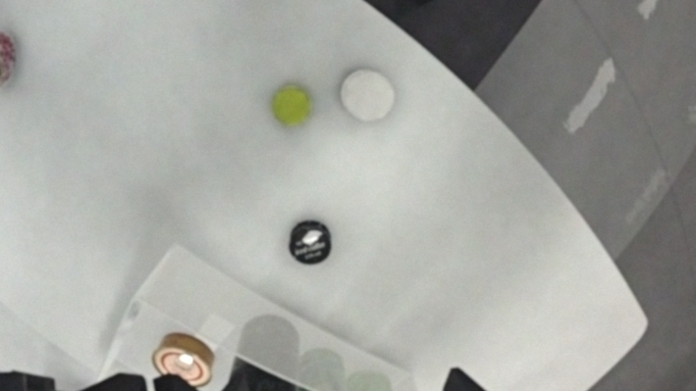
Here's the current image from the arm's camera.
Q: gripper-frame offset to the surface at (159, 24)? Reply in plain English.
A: In gripper coordinates, the offset from the fingertips to the surface at (159, 24) is 14.2 centimetres left, 13.9 centimetres up and 20.6 centimetres forward.
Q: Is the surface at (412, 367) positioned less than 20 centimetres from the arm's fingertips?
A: No
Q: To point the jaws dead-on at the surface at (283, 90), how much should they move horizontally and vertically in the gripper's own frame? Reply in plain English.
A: Depth aside, aligning with the surface at (283, 90) needs a move of 3.7 centimetres left and 7.6 centimetres up.
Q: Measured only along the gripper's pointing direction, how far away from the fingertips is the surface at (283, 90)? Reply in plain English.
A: The surface at (283, 90) lies ahead of the gripper tips, along the gripper axis, by 19.3 centimetres.
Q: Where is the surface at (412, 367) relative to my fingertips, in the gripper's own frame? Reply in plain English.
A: Measured from the fingertips in gripper coordinates, the surface at (412, 367) lies 10.8 centimetres right, 25.0 centimetres down and 20.3 centimetres forward.
